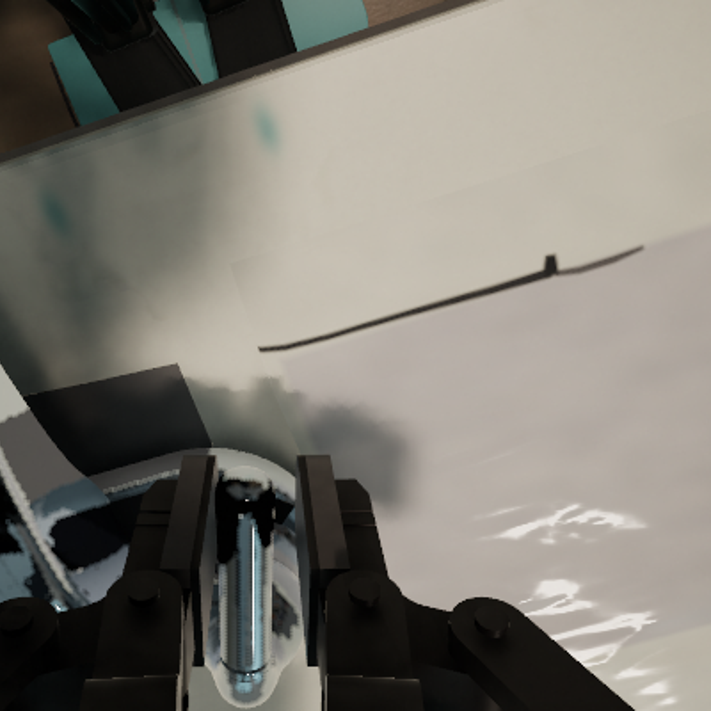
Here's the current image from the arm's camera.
How far left/right must the TCP travel to sit in line with the point at (16, 217)? Answer: The sideways correction needed to align the end effector with the point at (16, 217) is 60 mm left.
With 34 mm more along my pointing direction, would I still be short of the point at (16, 217)? Answer yes or no. Answer: yes
Test item: indicate whether the point at (628, 322) is located left or right of the gripper. Answer: Relative to the gripper, the point at (628, 322) is on the right.
Find the gripper-frame vertical offset from the pointing axis to the point at (628, 322). Answer: In the eye-in-hand camera, the up/down gap between the gripper's aim and the point at (628, 322) is 14 mm up.
If the gripper moves 34 mm in the direction it points, is it still short of the point at (628, 322), or not? Answer yes or no. Answer: yes
For the point at (16, 217), give the up-or-down offset from the gripper's boresight in the wrist image. Answer: In the gripper's frame, the point at (16, 217) sits relative to its pointing line, up or down, at 43 mm up.
